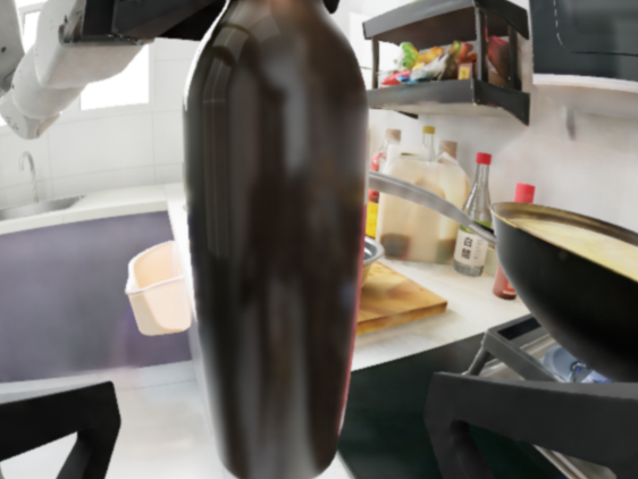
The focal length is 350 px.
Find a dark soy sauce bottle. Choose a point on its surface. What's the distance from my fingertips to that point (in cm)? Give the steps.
Where the fingertips would meet: pixel (270, 406), depth ≈ 8.5 cm
Dark soy sauce bottle: pixel (304, 107), depth ≈ 8.1 cm
Ahead = object depth - fingertip depth = 8.1 - 8.5 = -0.4 cm
Right of the fingertips ≈ 0.9 cm
Down from the fingertips ≈ -7.7 cm
Total distance = √(ahead² + right² + down²) = √((-0.4)² + 0.9² + (-7.7)²) = 7.8 cm
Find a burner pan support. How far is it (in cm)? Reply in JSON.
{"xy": [509, 354], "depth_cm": 24.9}
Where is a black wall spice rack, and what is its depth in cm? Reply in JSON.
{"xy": [447, 8], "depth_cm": 38.0}
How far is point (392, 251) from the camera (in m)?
0.638
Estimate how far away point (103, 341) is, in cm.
145.5
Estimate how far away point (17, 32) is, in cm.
33.0
